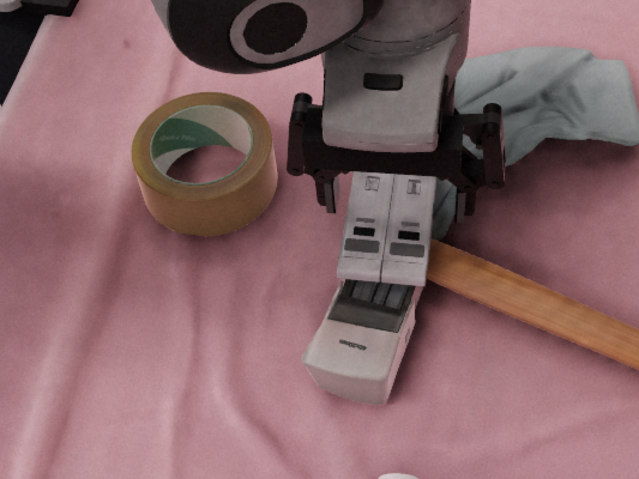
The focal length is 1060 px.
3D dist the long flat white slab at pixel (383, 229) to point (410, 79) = 188mm
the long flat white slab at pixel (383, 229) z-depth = 751mm
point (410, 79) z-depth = 581mm
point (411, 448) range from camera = 710mm
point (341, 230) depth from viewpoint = 816mm
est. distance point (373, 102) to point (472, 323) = 241mm
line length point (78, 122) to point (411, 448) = 402mm
